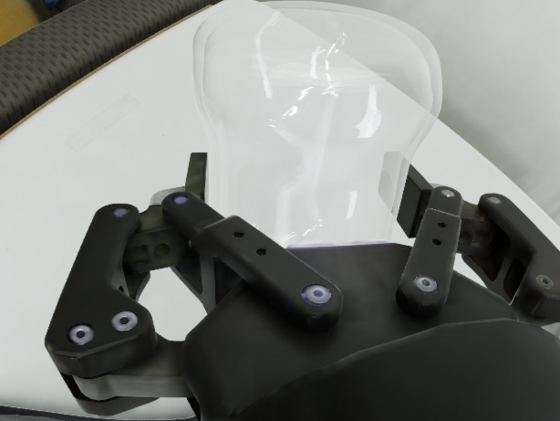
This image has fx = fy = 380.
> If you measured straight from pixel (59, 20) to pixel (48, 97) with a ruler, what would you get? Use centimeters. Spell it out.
Thirteen centimetres
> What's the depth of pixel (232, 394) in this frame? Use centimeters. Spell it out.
Six centimetres
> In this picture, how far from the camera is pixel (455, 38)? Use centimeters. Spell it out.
Fifty-five centimetres
